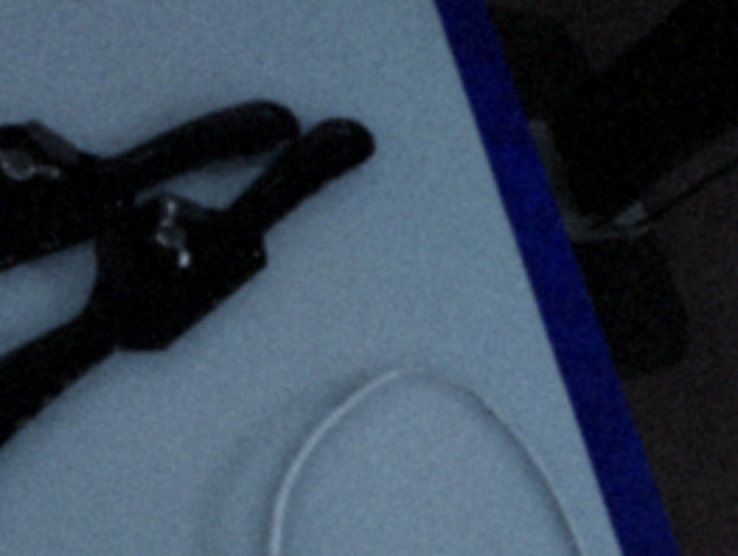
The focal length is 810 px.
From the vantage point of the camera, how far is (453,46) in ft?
1.383

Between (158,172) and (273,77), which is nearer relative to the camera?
(158,172)

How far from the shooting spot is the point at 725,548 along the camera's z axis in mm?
1330

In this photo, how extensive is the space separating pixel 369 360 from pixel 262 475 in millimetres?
61

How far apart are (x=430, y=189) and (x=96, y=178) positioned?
0.140 metres

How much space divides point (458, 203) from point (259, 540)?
17.2 cm

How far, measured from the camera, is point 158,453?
0.276 metres

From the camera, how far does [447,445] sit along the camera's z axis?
0.321 meters

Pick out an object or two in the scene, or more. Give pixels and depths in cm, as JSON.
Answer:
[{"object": "black spokeshave", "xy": [12, 200], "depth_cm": 27.6}]

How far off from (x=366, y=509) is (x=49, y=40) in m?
0.201

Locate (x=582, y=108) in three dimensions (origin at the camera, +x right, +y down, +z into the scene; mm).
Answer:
(269, -211, 986)

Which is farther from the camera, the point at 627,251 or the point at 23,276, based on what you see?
the point at 627,251

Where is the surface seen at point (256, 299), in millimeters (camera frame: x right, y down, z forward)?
(-38, 8, 312)

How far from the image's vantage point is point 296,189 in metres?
0.321

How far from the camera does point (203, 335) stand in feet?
0.979

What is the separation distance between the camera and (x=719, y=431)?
56.63 inches

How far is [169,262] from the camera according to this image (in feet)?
0.946

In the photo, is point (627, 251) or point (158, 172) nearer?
point (158, 172)
